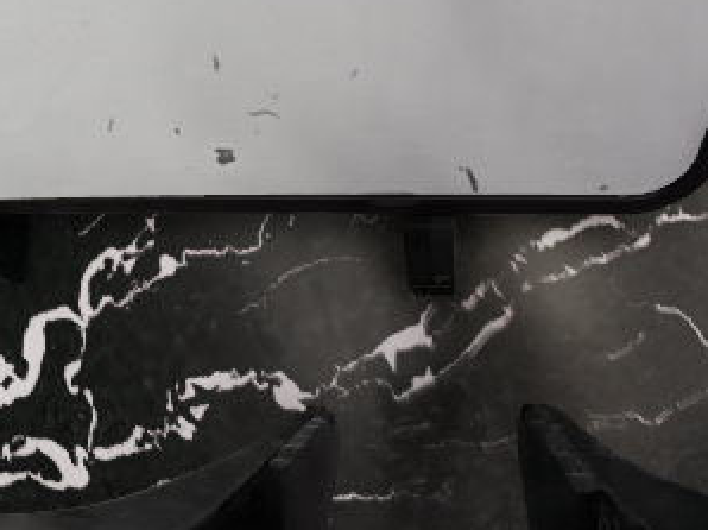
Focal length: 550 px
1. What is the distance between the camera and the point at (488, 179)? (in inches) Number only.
4.9
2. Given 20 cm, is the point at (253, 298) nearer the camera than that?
yes
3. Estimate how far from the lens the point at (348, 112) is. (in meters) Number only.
0.113
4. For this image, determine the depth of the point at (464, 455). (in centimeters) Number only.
15.9
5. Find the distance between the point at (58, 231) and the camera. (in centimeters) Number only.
18.6
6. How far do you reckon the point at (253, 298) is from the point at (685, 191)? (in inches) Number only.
5.0
